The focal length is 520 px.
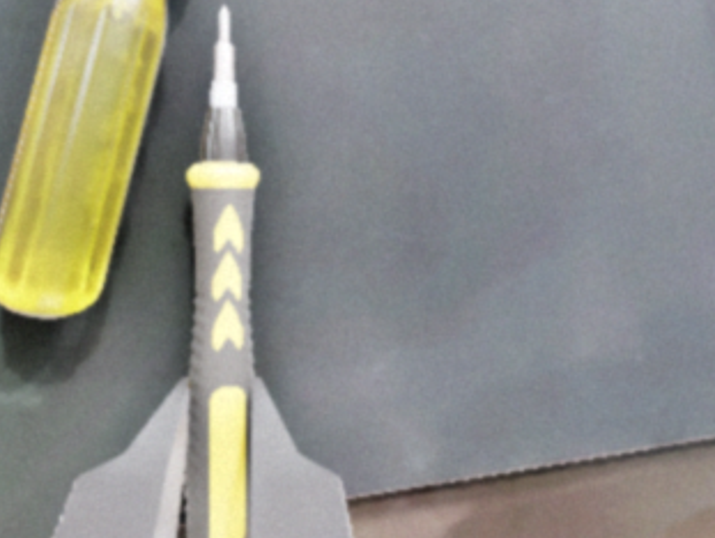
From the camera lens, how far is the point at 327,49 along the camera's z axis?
10.9 centimetres

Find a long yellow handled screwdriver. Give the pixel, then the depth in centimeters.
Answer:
(106, 70), 8.2 centimeters

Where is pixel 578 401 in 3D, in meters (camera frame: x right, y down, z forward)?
(0.044, 0.025, 0.134)

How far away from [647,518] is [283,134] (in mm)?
118

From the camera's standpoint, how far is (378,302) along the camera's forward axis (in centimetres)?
12.1

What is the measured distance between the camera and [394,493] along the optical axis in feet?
0.439

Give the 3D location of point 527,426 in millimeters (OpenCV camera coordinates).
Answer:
(33, 31, 132)

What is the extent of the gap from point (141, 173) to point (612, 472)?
12.5cm

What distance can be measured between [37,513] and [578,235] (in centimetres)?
13.2

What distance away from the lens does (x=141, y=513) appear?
0.233 ft

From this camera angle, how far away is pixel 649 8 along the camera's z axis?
123 mm

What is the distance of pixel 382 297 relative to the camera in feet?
0.397

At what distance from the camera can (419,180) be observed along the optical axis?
11.8cm

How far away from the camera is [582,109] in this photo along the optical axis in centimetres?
12.4
